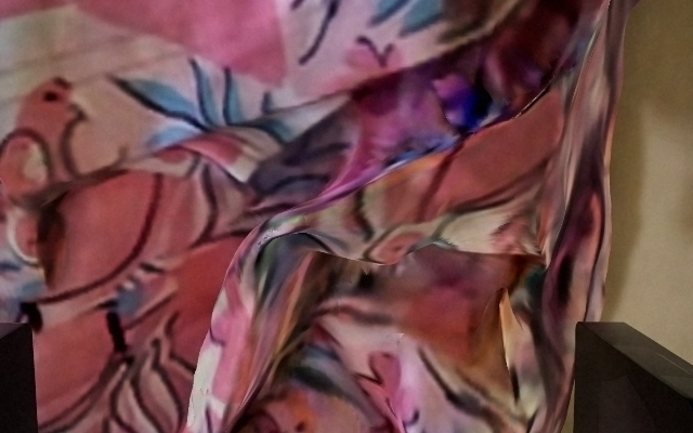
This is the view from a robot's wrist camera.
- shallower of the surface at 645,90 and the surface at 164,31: The surface at 164,31.
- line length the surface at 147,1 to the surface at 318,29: 0.04 meters.
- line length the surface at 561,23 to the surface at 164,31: 0.08 meters.
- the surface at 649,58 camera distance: 0.21 meters.
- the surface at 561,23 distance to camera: 0.12 meters.
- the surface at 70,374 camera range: 0.15 meters.
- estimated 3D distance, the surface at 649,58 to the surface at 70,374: 0.18 meters.
